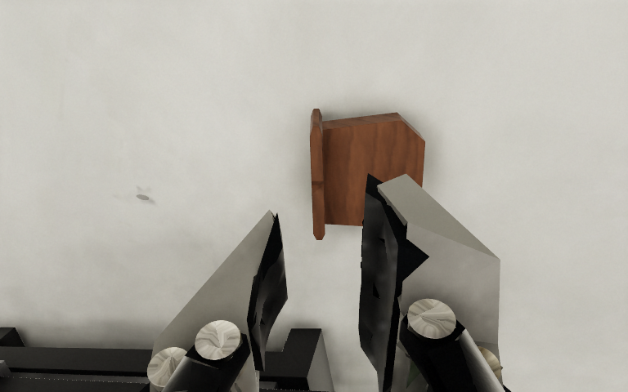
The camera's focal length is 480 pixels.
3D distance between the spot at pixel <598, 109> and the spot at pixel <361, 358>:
13 cm
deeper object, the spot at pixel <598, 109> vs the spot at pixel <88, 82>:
the spot at pixel <88, 82>
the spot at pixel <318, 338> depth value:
20 cm
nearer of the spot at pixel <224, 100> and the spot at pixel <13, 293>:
the spot at pixel <224, 100>
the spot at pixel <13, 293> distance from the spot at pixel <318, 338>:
16 cm
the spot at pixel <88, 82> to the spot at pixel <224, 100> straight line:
5 cm
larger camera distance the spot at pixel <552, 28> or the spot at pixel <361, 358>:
the spot at pixel <361, 358>
